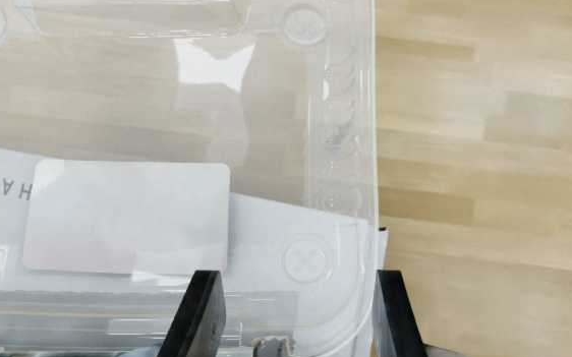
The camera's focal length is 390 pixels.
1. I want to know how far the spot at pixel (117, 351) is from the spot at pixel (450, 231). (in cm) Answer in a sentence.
The distance separating the spot at pixel (117, 351) and the spot at pixel (450, 231) is roughly 27 cm.
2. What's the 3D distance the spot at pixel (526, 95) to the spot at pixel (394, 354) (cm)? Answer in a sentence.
Going straight from the spot at pixel (526, 95) to the spot at pixel (394, 354) covers 35 cm.
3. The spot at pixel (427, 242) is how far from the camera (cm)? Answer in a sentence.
The spot at pixel (427, 242) appears at a camera distance of 34 cm.
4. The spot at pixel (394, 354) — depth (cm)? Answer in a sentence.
The distance from the camera to the spot at pixel (394, 354) is 9 cm.
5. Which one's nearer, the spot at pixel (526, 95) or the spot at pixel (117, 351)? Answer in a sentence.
The nearer to the camera, of the spot at pixel (526, 95) and the spot at pixel (117, 351), is the spot at pixel (117, 351).
